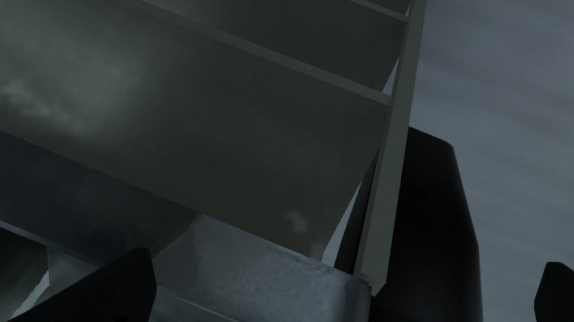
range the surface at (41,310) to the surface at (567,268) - 0.10 m
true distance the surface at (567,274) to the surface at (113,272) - 0.09 m
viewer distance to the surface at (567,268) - 0.10 m
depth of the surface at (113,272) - 0.10 m
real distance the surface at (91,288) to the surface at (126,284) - 0.01 m
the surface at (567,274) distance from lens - 0.10 m
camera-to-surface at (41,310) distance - 0.09 m
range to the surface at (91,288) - 0.10 m
